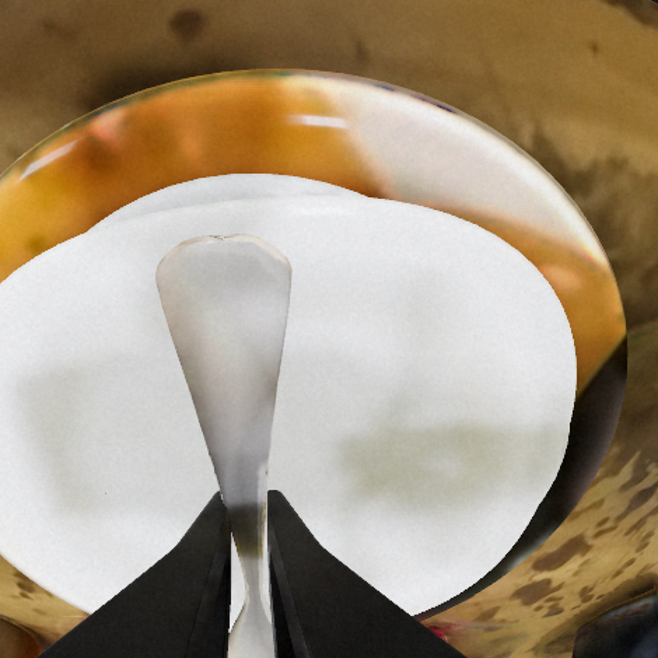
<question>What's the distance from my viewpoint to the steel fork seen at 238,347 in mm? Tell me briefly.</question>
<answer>Approximately 66 mm.</answer>
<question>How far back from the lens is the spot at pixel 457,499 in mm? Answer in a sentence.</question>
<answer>The spot at pixel 457,499 sits about 176 mm away.</answer>
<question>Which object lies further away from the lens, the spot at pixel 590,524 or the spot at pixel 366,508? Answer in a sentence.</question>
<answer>It would be the spot at pixel 590,524.</answer>
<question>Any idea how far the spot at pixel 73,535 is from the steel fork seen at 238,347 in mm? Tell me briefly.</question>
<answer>Best guess: 147 mm.</answer>
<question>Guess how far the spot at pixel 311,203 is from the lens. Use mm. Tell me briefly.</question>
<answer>Depth: 102 mm.</answer>
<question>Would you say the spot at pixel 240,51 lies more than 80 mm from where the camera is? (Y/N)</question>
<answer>Y</answer>
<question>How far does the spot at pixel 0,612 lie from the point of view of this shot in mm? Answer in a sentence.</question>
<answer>Its depth is about 238 mm.</answer>
